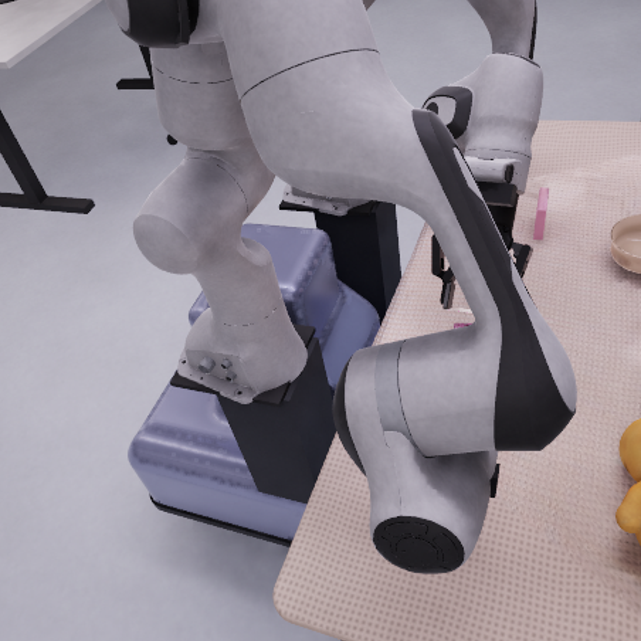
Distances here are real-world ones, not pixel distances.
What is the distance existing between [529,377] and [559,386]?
0.083 feet

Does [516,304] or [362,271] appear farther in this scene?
[362,271]

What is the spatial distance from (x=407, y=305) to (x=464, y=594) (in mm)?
501

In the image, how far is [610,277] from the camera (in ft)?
3.54

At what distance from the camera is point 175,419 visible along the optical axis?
1.46 meters

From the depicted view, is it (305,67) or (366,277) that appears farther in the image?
(366,277)

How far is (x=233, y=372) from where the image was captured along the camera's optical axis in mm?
1000

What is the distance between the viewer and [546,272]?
3.637 ft

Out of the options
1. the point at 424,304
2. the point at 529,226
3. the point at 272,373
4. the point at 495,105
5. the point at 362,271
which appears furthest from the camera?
the point at 362,271

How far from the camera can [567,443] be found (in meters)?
0.87

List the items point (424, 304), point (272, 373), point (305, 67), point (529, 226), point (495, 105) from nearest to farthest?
point (305, 67), point (495, 105), point (272, 373), point (424, 304), point (529, 226)

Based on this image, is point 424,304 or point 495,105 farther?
point 424,304

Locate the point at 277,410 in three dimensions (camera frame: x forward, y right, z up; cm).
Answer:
(103.0, -7.1, -14.8)

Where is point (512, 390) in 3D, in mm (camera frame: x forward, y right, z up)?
(429, 129, -48)

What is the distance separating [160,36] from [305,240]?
2.428ft

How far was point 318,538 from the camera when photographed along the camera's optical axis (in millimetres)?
825

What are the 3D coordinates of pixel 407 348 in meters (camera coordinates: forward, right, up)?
(0.487, 0.067, -0.021)

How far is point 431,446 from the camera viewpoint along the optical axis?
473 mm

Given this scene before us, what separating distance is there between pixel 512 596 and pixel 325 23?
0.65 meters

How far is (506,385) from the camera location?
0.43 metres

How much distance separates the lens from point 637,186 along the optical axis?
1.24m

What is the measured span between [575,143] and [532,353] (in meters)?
1.09

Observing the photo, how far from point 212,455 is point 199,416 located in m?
0.14
